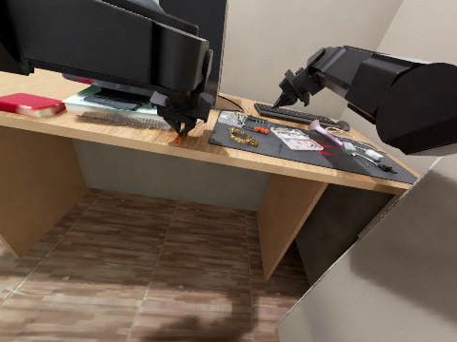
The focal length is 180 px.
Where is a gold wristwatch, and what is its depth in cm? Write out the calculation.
Pixel: (232, 130)
Opposite edges: (229, 130), (257, 147)
Span in pixels = √((257 − 229)² + (147 − 130)²) = 33 px
True span ≈ 8.2 cm
Distance from the camera = focal length × true span ÷ span in pixels = 180 × 8.2 ÷ 33 = 44.7 cm
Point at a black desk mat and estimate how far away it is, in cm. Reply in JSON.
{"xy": [345, 160], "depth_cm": 52.0}
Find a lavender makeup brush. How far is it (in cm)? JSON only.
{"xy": [312, 126], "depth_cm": 67.3}
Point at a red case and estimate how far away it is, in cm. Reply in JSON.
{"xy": [38, 107], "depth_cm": 34.6}
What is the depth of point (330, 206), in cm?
94.8
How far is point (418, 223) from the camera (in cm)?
34.9
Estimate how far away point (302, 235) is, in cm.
117.1
